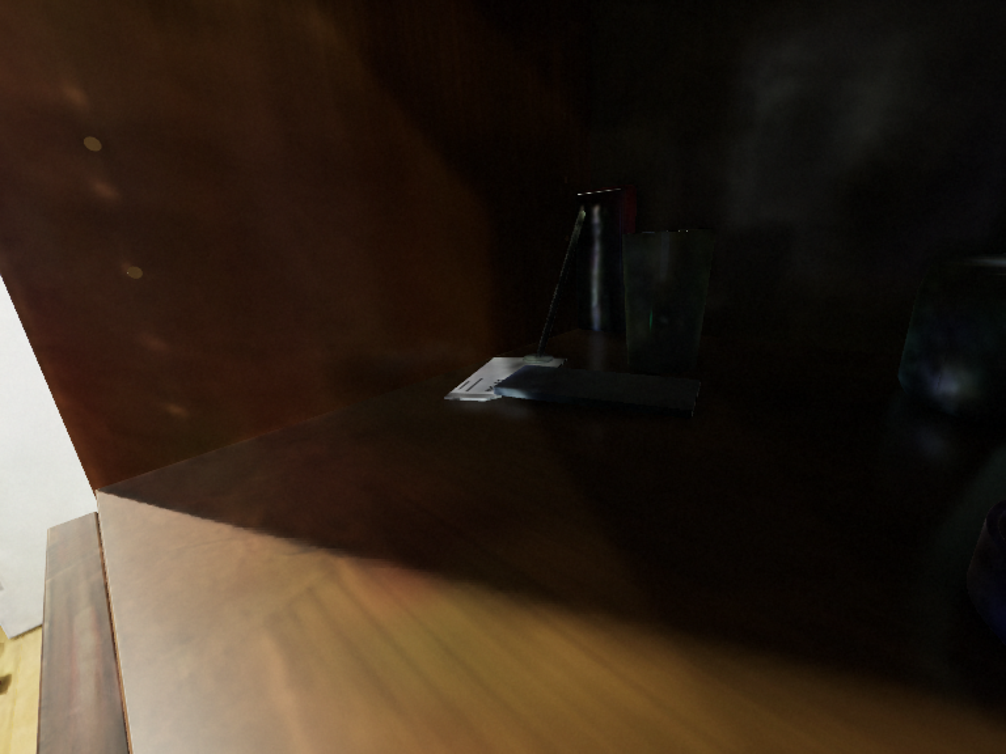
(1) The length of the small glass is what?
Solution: 0.085 m
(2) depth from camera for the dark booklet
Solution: 0.229 m
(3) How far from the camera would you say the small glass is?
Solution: 0.248 m
